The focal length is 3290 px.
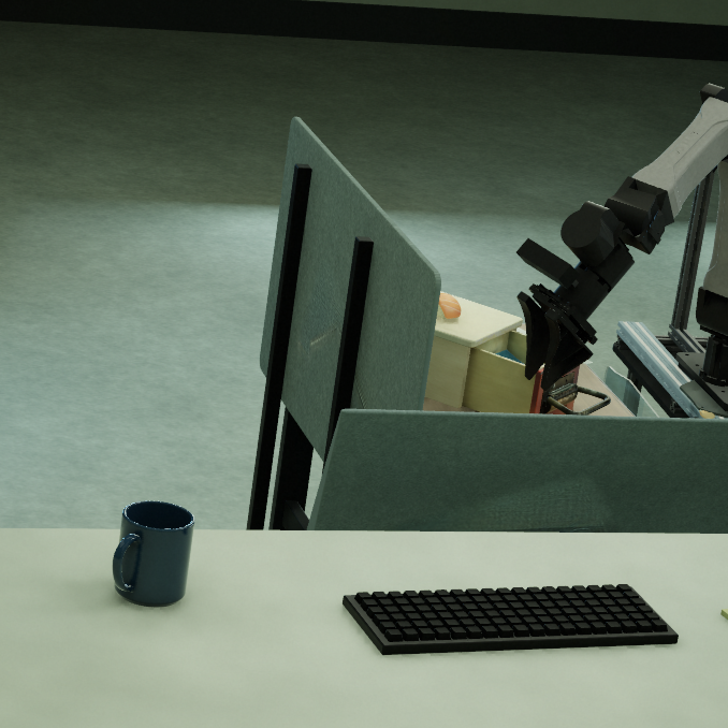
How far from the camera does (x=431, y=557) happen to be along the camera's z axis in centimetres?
384.8

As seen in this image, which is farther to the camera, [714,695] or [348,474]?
[348,474]

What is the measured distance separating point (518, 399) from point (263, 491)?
0.51 metres

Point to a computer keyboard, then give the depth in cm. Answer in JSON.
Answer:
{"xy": [476, 624], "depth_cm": 365.2}

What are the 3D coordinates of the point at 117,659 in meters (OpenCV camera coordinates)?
(-0.261, 0.313, 3.482)

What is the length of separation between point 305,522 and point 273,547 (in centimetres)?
94.2

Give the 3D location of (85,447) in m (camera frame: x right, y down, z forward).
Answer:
(-0.502, 0.150, 5.927)

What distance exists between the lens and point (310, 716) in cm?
341.8

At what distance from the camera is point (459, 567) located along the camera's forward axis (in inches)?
150.89

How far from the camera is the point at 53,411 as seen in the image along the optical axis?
6.07 metres

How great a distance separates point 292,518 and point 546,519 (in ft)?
2.25

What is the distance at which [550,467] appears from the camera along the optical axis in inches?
162.81

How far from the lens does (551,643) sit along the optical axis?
11.980ft

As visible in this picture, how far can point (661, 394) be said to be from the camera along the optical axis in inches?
186.48

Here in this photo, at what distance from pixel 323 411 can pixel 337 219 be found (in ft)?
0.88

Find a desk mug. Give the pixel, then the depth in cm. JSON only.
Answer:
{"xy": [158, 551], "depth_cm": 358.9}

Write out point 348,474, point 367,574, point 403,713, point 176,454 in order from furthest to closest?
point 176,454 → point 348,474 → point 367,574 → point 403,713

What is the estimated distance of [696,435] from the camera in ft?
13.64

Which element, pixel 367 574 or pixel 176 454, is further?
pixel 176 454
